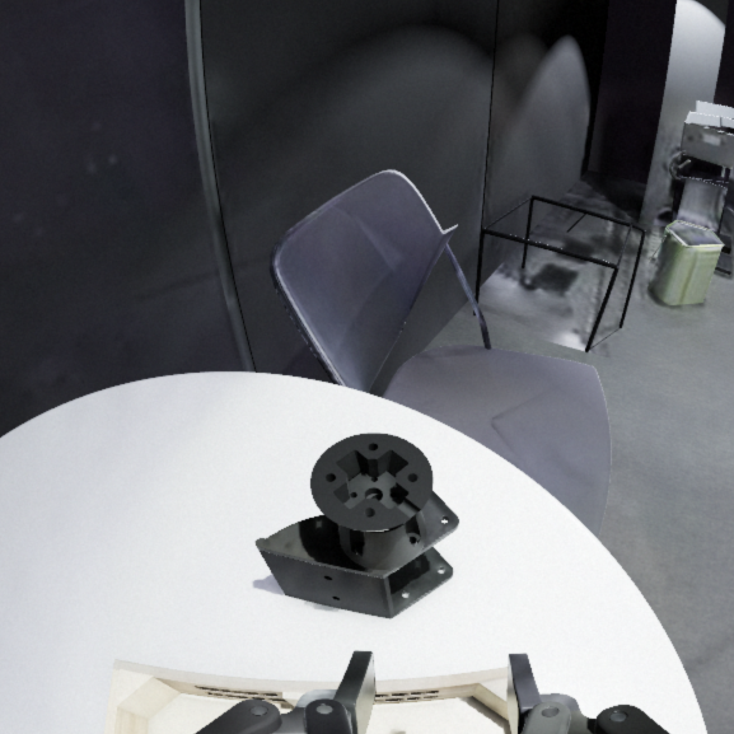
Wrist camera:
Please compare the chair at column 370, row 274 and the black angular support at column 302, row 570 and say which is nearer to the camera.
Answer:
the black angular support
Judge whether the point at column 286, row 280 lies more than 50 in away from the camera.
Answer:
no
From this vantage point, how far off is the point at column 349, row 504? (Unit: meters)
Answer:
0.286 m
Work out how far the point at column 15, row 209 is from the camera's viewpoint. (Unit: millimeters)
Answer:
666 mm
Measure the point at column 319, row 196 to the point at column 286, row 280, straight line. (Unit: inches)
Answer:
32.5 in
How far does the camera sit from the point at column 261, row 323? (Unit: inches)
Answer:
51.3 in
